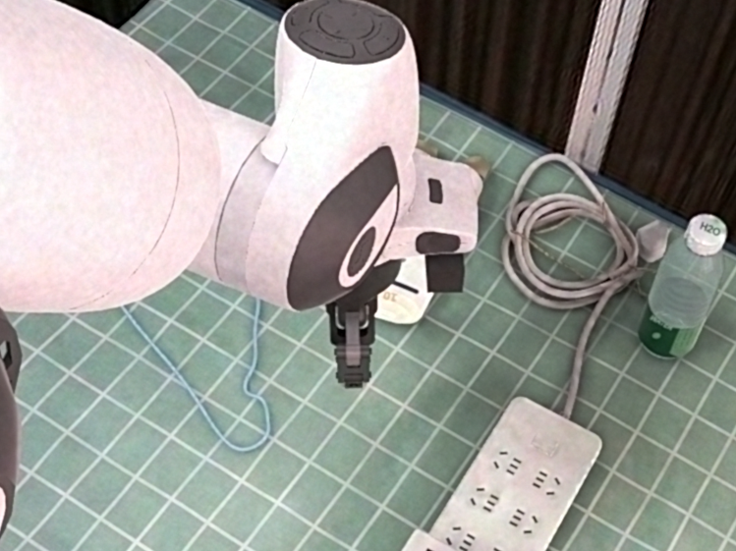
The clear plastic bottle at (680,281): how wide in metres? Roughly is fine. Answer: I'd put it at 0.06 m.
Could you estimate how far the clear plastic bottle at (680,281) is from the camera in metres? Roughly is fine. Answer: Around 0.99 m.
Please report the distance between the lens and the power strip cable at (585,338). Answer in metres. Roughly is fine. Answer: Looks like 1.09 m.
